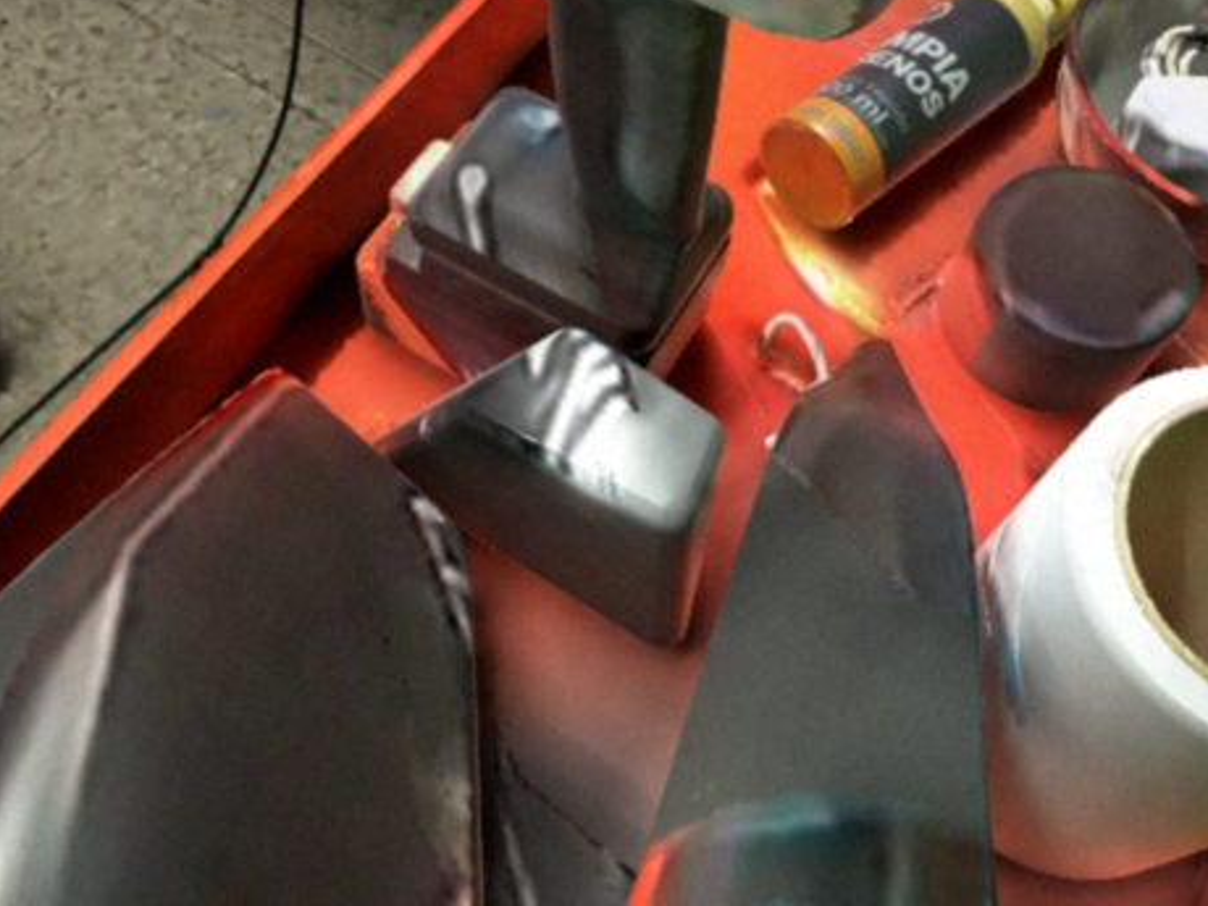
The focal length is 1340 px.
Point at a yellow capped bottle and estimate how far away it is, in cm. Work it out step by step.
Location: (936, 103)
Edge pixels: (777, 196), (1032, 0)
Span in the image = sqrt((1032 - 777)^2 + (196 - 0)^2) = 322 px
Physical span: about 11.9 cm
Depth = focal length * physical span / span in the image = 1340 * 11.9 / 322 = 49.5 cm
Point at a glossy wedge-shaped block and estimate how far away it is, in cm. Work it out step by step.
Location: (618, 500)
Edge pixels: (458, 386), (703, 549)
Span in the image = sqrt((703 - 458)^2 + (549 - 386)^2) = 294 px
Physical span: about 8.1 cm
Depth = focal length * physical span / span in the image = 1340 * 8.1 / 294 = 36.9 cm
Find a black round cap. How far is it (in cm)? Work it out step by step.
Location: (1067, 258)
Edge pixels: (997, 393), (1136, 184)
Span in the image = sqrt((1136 - 997)^2 + (393 - 184)^2) = 251 px
Physical span: about 8.5 cm
Depth = focal length * physical span / span in the image = 1340 * 8.5 / 251 = 45.4 cm
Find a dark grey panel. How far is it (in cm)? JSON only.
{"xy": [860, 573], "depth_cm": 34.0}
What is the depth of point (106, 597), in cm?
34.2
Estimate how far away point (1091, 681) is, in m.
0.296
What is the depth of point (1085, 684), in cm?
29.8
